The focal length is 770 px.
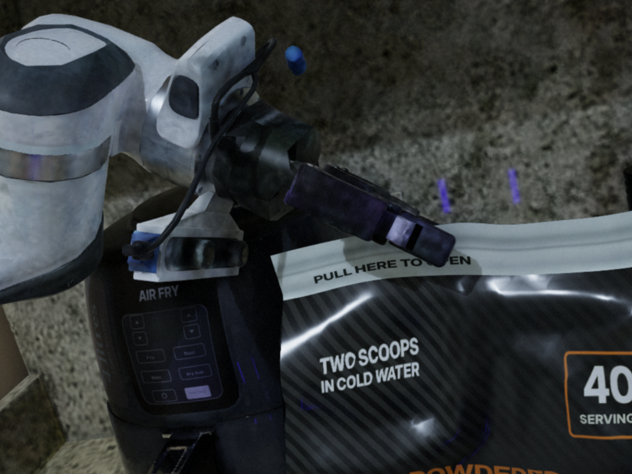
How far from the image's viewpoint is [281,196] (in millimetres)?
536

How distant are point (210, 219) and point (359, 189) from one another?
13.8 cm

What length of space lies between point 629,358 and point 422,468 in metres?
0.157

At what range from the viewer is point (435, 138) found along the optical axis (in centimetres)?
81.9

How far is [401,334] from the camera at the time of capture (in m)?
0.535

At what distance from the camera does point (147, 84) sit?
21.14 inches

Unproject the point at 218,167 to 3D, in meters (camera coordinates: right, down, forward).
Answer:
(-0.066, -0.048, 0.529)

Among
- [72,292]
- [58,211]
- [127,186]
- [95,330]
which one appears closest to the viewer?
[58,211]

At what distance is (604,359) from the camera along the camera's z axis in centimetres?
47.3

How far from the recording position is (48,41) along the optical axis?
1.640 ft

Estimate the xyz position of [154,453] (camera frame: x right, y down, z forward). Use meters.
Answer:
(-0.145, 0.194, 0.697)

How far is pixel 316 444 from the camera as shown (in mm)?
534

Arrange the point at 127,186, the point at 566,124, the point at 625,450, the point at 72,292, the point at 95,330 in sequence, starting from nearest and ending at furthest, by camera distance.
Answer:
the point at 625,450 < the point at 95,330 < the point at 566,124 < the point at 127,186 < the point at 72,292

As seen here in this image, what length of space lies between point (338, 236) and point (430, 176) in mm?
171

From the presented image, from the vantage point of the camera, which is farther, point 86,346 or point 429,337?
point 86,346

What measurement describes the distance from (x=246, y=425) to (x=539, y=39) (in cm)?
46.4

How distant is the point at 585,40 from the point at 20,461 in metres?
0.822

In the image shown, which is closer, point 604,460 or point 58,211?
point 604,460

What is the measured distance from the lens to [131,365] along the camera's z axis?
2.208ft

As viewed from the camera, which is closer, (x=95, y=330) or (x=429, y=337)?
(x=429, y=337)

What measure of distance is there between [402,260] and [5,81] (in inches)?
10.89

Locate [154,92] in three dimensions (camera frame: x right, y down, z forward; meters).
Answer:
(-0.111, -0.099, 0.533)

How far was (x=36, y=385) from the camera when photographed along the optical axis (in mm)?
1027
